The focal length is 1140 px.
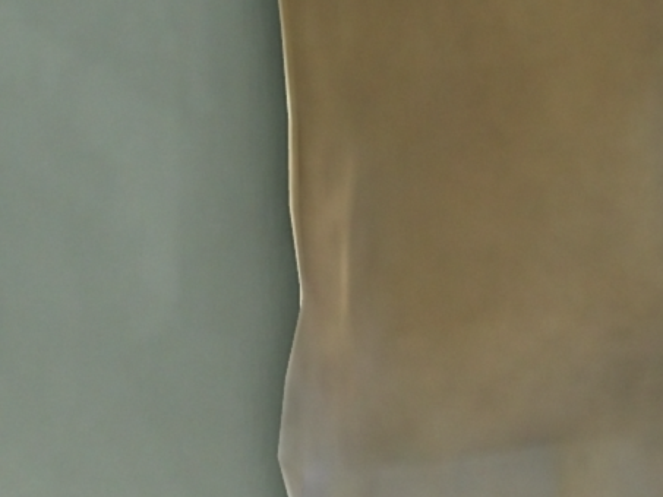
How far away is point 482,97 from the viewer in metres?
0.061

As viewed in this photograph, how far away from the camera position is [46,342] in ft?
0.260

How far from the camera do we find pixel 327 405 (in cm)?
6.7

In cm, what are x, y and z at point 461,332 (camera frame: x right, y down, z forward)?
(0.7, 0.5, 6.3)

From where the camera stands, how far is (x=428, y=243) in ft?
0.206

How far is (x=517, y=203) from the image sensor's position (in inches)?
2.43

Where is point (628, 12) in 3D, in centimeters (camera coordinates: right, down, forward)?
(1.5, -1.2, 5.9)

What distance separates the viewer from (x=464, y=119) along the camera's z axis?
0.061m

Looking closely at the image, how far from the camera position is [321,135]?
64mm

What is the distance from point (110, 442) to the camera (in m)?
0.081

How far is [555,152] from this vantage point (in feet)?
0.201

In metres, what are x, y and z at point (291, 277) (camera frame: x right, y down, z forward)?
(-0.002, 0.002, 0.076)
